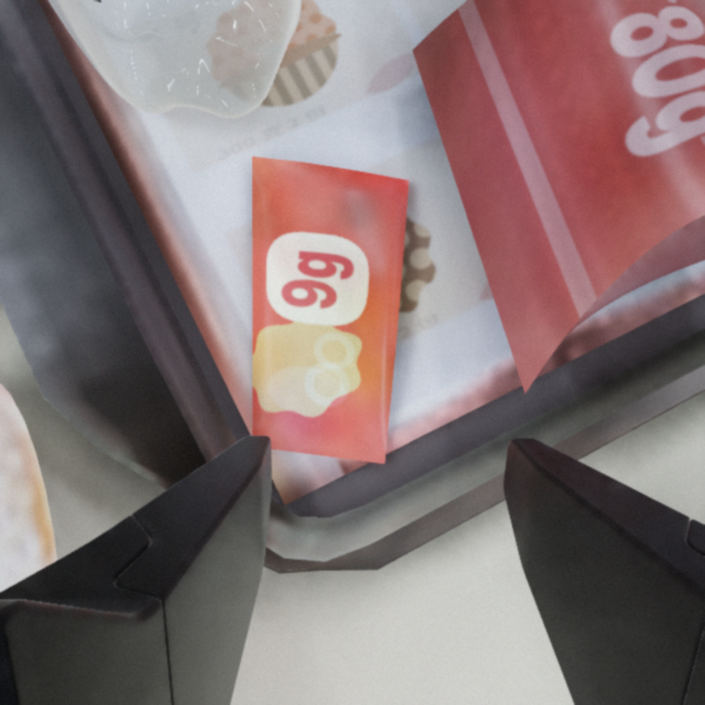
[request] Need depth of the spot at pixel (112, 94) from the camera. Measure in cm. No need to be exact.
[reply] 20 cm.
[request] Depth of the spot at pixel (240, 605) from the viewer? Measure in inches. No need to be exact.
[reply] 3 in.
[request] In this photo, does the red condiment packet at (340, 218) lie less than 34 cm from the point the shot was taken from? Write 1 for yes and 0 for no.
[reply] 1
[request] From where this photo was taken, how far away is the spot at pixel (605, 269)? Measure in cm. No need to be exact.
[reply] 14 cm.
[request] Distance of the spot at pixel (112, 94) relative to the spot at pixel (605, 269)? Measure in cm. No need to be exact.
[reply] 15 cm.
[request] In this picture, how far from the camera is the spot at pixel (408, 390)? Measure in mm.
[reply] 183 mm.
